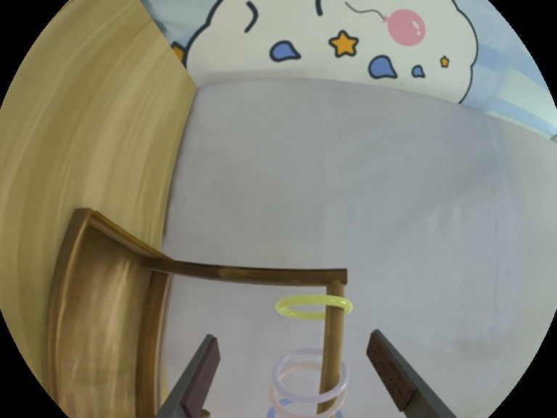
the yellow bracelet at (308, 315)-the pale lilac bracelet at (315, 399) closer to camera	the pale lilac bracelet
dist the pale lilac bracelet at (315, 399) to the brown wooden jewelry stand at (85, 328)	22.1 cm
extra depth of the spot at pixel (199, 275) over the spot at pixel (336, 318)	4.0 cm
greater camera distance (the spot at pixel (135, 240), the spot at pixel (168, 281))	the spot at pixel (168, 281)
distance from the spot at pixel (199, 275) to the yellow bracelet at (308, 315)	12.5 cm
